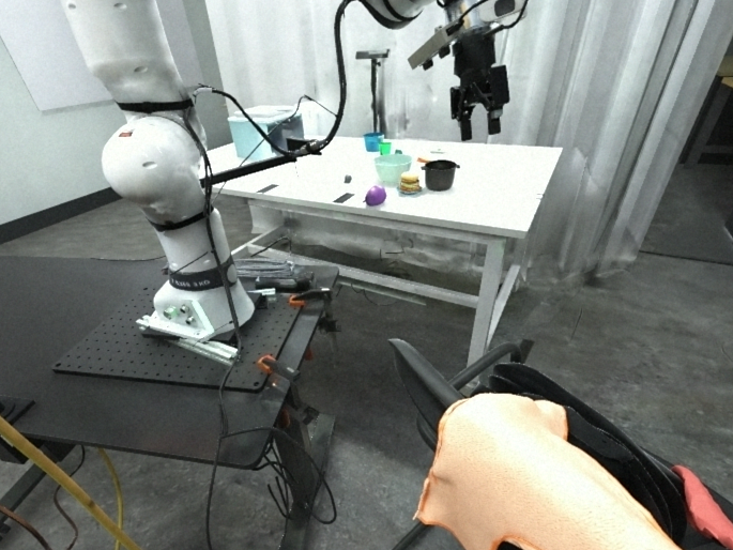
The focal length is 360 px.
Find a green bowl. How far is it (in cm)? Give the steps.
Position in the image: (393, 166)
Edge pixels: (374, 168), (410, 168)
Span in the image = 410 − 374 = 36 px
Actual span ≈ 13.8 cm
Distance = focal length × actual span / span in the image = 360 × 13.8 / 36 = 138.0 cm
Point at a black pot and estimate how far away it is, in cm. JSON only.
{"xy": [433, 178], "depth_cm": 127.3}
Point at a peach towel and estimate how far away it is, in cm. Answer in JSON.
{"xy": [520, 485], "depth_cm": 28.6}
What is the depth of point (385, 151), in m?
1.637
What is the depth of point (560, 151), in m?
1.613
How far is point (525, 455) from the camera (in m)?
0.290
